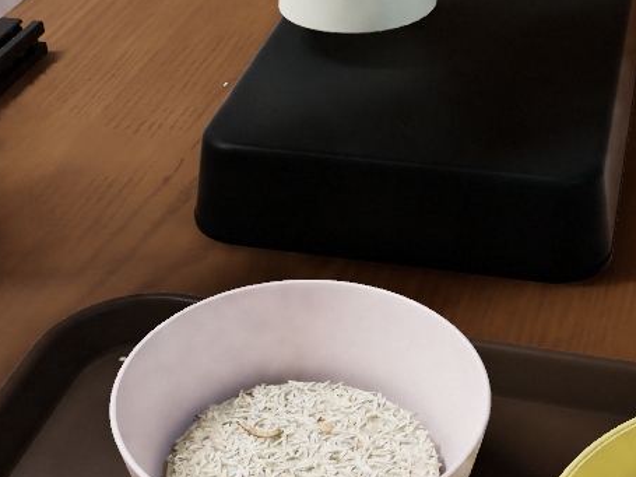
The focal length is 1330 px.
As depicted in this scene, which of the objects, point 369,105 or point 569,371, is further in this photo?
point 369,105

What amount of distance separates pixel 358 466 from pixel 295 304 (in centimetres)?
6.4

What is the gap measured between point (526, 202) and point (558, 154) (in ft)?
0.09

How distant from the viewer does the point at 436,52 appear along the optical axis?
631 millimetres

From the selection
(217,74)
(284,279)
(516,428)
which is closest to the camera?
(516,428)

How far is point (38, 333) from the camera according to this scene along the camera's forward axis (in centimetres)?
53.3

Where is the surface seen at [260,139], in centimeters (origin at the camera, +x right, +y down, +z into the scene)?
(-2.4, -4.2, 56.6)

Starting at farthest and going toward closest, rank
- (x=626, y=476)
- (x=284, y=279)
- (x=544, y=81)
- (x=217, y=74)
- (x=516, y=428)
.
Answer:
(x=217, y=74)
(x=544, y=81)
(x=284, y=279)
(x=516, y=428)
(x=626, y=476)

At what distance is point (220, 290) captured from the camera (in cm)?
55.4

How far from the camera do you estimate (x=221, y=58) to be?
0.74 metres

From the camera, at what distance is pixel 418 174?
0.54 m

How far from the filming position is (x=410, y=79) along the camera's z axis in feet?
2.00

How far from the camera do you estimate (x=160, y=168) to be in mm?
640

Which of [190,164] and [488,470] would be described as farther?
[190,164]

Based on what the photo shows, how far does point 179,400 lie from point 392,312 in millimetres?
79

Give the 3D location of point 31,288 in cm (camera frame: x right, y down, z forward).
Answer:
(-12.1, 2.1, 55.9)

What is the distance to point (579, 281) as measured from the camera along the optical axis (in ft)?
1.81

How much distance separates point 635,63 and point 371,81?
166mm

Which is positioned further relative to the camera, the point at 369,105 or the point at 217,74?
the point at 217,74

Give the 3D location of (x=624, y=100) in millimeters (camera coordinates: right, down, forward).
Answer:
(145, -65, 630)

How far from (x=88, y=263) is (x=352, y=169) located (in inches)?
4.81

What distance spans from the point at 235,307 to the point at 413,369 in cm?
6.5

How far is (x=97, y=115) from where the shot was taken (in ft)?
2.26
